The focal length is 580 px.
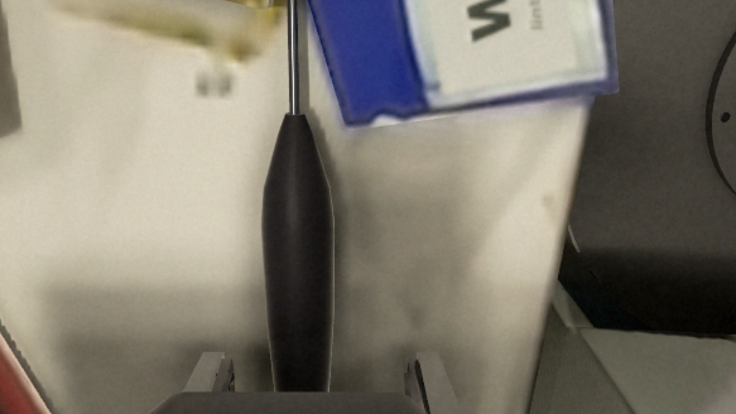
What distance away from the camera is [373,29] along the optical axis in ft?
0.346

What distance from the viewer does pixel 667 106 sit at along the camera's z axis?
531 mm

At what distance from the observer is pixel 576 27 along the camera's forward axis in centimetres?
10.6

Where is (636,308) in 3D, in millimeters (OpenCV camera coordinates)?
(273, 103, 607)

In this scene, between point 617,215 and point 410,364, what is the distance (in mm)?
501

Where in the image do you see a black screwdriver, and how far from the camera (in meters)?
[289,210], 0.106 meters

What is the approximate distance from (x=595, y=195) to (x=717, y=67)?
14.8 cm

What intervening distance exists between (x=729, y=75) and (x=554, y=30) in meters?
0.499

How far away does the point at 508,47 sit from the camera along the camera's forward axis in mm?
107

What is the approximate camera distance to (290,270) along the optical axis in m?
0.109

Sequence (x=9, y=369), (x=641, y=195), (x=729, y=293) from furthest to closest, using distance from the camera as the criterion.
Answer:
1. (x=729, y=293)
2. (x=641, y=195)
3. (x=9, y=369)

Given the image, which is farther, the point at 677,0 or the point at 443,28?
the point at 677,0

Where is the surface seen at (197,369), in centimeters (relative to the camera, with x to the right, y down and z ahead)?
(-3.5, 3.3, 11.8)

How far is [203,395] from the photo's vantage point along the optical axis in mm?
50

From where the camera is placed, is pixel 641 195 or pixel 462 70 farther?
pixel 641 195

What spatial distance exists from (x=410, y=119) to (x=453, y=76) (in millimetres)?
11

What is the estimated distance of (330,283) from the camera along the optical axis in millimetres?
115

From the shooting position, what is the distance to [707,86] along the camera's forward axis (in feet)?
1.727
